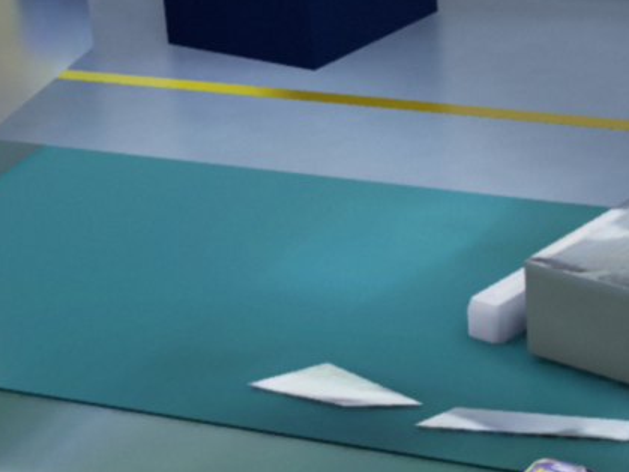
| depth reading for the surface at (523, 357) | 1.22 metres |
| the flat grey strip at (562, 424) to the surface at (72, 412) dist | 0.28 metres |
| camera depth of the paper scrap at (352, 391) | 1.20 metres |
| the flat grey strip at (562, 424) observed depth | 1.14 metres |
